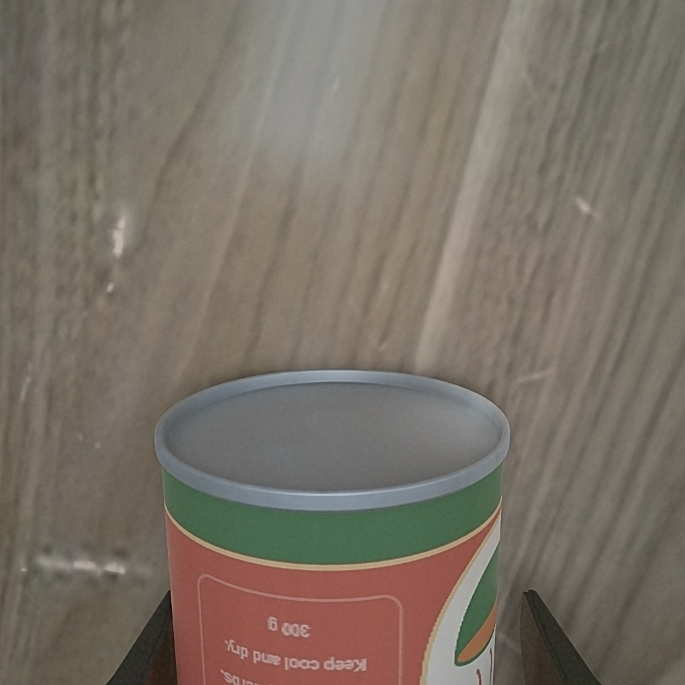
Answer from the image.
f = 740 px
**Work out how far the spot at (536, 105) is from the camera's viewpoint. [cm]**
That's 16.1 cm.

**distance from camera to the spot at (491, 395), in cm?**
17.7 cm.

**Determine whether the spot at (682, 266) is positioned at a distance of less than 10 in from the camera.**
yes

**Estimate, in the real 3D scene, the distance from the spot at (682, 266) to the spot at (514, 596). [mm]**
That's roughly 91 mm.

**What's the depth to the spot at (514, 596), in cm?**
Close to 19.0 cm.

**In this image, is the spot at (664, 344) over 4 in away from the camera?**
yes

